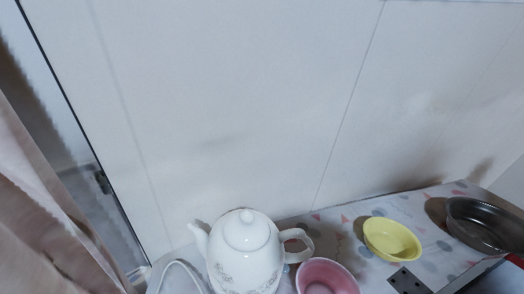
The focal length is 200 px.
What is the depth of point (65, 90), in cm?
24.4
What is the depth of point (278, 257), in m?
0.344
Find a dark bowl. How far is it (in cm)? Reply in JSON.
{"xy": [474, 218], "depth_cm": 55.5}
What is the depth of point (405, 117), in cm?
49.1
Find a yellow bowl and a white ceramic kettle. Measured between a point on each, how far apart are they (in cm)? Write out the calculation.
Yellow bowl: pixel (402, 244), depth ≈ 49.2 cm
White ceramic kettle: pixel (257, 284), depth ≈ 32.9 cm
Offset across the image ≈ 37.2 cm
Depth offset = 49.2 - 32.9 = 16.3 cm
Total distance = sqrt(offset across the image^2 + depth offset^2) = sqrt(37.2^2 + 16.3^2) = 40.6 cm
